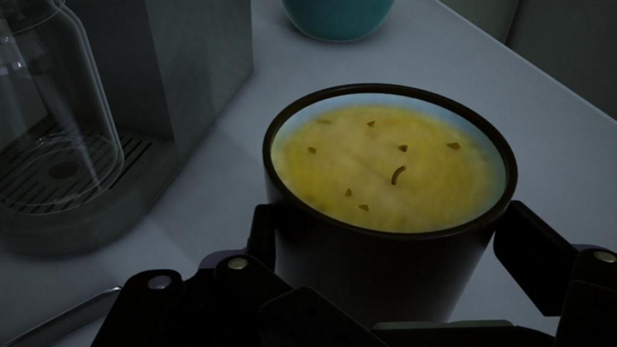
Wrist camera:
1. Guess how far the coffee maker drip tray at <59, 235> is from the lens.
25.9 centimetres
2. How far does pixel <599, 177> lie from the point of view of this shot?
34.1 centimetres
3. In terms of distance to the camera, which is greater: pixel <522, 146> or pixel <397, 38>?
pixel <397, 38>
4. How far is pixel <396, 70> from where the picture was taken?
45.8 centimetres
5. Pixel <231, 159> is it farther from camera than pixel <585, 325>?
yes
